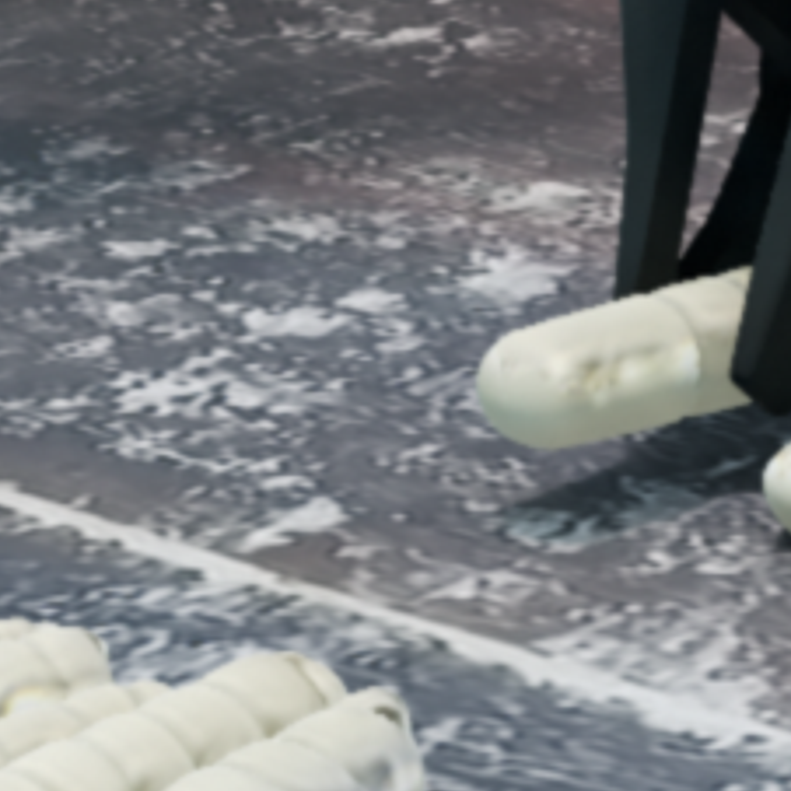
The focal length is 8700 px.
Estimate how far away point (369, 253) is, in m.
1.469
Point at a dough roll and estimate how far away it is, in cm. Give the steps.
Position in the image: (694, 344)
Edge pixels: (607, 304), (640, 429)
Apparent span = √((640 - 607)² + (429 - 304)²) = 129 px
Actual span ≈ 2.0 cm
Distance = focal length × actual span / apparent span = 8700 × 2.0 / 129 = 134.9 cm
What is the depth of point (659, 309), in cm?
133.9
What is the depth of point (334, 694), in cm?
122.6
